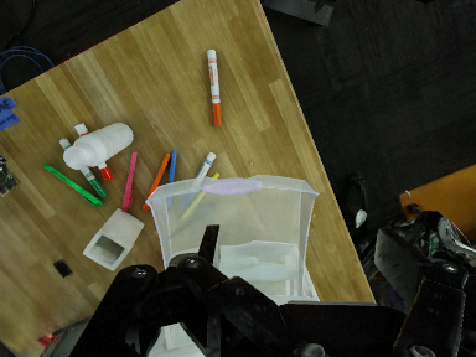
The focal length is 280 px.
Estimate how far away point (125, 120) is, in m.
0.556
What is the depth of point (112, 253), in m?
0.583
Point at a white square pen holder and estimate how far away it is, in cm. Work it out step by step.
Pixel: (112, 244)
Edge pixels: (99, 262), (130, 215)
Size in the image = sqrt((130 - 99)^2 + (262 - 215)^2) = 56 px
True size: about 11.0 cm
Distance = focal length * true size / size in the image = 280 * 11.0 / 56 = 55.0 cm
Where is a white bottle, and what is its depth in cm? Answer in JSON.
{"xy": [122, 134], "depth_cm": 51.1}
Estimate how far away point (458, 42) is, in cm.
125.9
